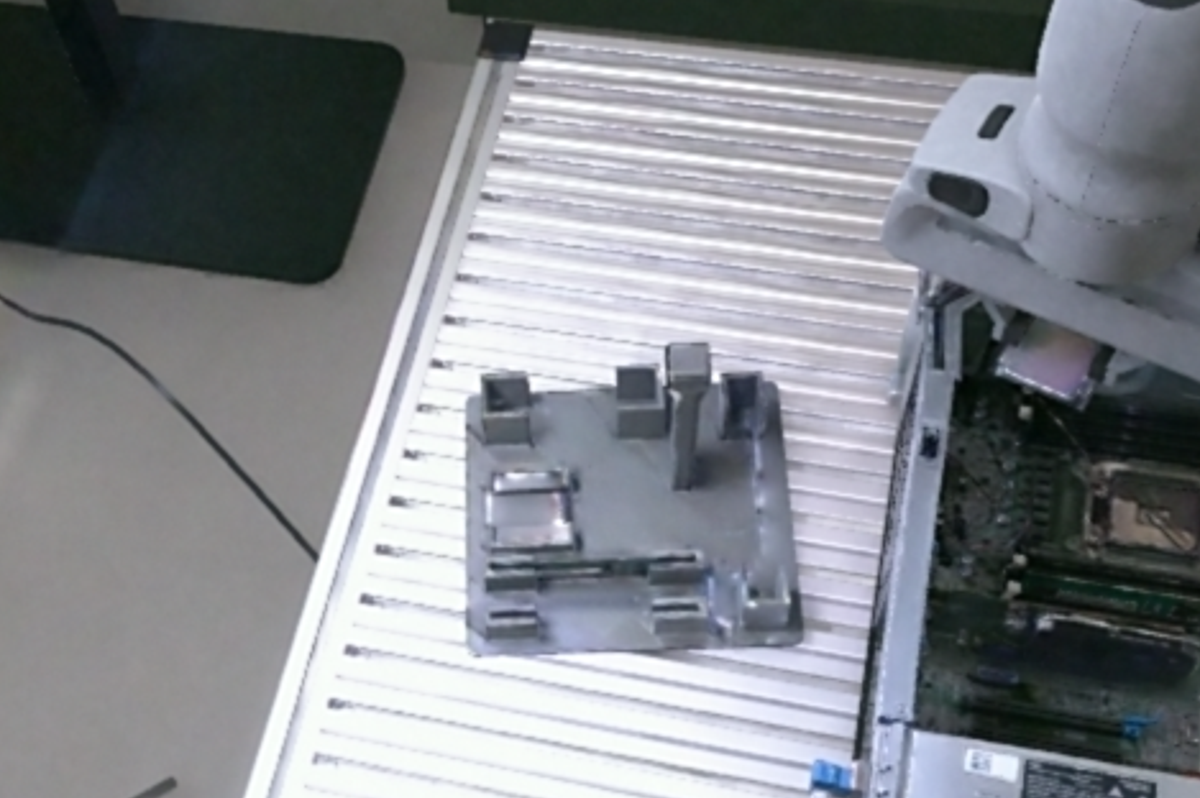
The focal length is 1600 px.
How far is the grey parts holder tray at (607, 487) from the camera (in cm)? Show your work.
True size ~ 22.2 cm
Edge pixels: (465, 504), (787, 493)
Size in pixels = sqrt((787 - 465)**2 + (504 - 493)**2) = 322 px
Distance from the camera = focal length * true size / size in pixels = 1600 * 22.2 / 322 = 110.3 cm
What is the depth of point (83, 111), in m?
2.421
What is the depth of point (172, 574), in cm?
208.0
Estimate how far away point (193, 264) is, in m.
2.277
